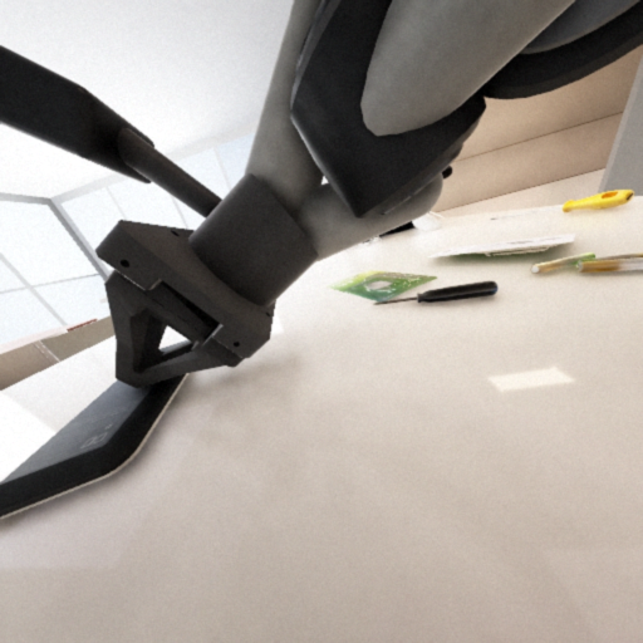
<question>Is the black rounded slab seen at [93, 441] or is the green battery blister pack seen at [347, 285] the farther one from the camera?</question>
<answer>the green battery blister pack</answer>
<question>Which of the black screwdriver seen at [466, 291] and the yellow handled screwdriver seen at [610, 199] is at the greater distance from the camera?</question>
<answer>the yellow handled screwdriver</answer>
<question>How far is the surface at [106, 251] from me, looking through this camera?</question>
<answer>0.060 meters</answer>
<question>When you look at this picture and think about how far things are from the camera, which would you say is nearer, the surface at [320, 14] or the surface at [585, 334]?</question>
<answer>the surface at [320, 14]</answer>
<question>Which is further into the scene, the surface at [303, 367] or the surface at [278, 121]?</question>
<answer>the surface at [303, 367]</answer>
